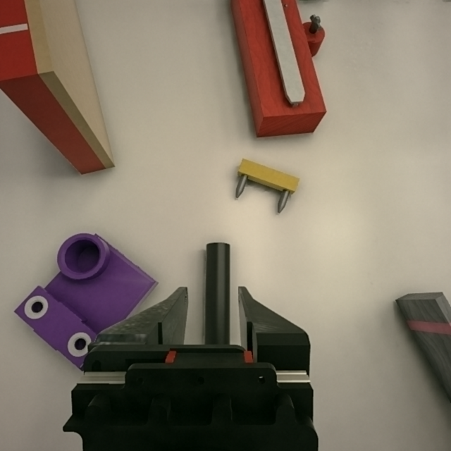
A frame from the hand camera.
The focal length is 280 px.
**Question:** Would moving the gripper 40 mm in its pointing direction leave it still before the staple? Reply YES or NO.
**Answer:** YES

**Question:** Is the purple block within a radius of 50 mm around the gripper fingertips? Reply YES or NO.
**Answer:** NO

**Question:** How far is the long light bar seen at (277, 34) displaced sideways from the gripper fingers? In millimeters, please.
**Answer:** right: 56

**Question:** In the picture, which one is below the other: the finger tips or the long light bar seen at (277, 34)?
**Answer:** the finger tips

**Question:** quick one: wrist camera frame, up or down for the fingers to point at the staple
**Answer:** up

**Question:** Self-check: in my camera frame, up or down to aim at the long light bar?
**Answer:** up

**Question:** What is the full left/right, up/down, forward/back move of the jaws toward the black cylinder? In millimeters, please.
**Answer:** right: 0, then up: 8, then forward: 27

